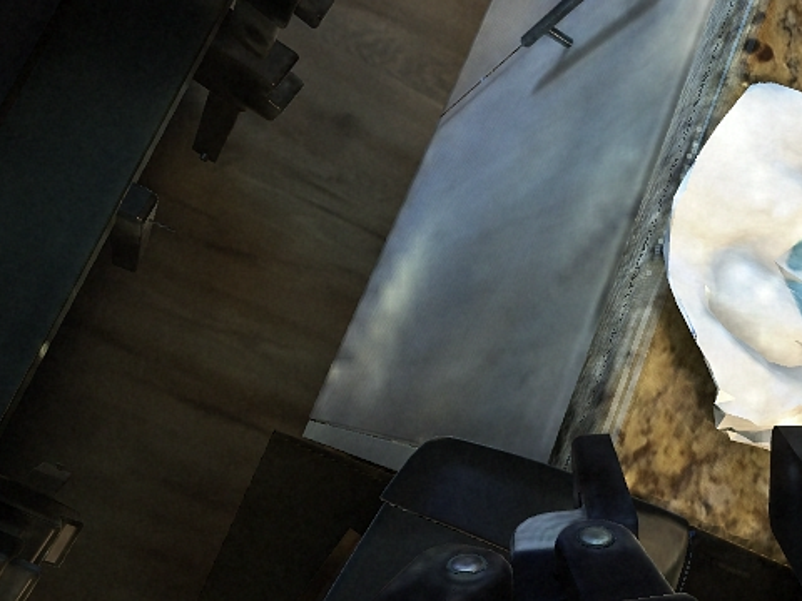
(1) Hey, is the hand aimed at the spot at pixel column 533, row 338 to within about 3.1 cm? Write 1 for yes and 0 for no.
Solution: 0
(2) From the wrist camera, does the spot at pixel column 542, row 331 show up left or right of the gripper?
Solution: left
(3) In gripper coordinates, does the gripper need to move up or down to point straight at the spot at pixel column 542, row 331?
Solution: down
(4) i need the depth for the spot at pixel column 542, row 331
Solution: 50.2 cm
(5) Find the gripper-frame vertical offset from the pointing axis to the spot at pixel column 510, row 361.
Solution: 8.9 cm down
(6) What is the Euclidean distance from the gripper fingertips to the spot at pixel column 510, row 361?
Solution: 36.0 cm
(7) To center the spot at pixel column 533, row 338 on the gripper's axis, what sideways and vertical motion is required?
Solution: 2.1 cm left, 7.1 cm down
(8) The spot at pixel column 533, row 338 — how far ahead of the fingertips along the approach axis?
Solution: 33.4 cm
